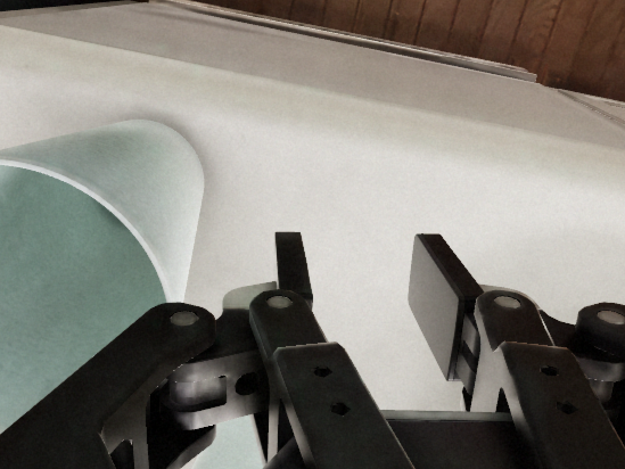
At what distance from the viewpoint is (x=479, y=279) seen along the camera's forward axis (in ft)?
1.001

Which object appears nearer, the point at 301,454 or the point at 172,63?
the point at 301,454

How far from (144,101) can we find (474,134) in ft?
0.497

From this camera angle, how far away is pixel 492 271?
0.303m

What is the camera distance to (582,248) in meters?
0.298

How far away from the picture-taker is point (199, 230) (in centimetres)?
30.0

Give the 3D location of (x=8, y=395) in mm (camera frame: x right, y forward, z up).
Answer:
(-97, 198, -51)

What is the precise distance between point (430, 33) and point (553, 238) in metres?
0.905

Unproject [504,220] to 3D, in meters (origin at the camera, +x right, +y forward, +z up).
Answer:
(0.088, 0.294, 0.007)

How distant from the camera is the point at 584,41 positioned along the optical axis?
1.106 m

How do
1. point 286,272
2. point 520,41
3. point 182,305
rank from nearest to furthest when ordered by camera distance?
point 182,305 < point 286,272 < point 520,41

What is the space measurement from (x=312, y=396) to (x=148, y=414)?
0.041 metres

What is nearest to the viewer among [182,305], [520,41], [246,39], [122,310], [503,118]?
[182,305]

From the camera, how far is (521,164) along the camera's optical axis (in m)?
0.288

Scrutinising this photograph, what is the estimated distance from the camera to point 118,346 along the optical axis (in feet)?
0.351

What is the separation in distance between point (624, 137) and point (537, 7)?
23.43 inches

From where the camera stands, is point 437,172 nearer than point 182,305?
No

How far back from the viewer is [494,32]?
3.649 feet

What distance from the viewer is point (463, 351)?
13.9 cm

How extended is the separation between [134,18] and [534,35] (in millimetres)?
725

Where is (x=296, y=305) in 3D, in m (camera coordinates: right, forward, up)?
(-0.003, 0.123, -0.014)

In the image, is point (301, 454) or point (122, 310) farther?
point (122, 310)
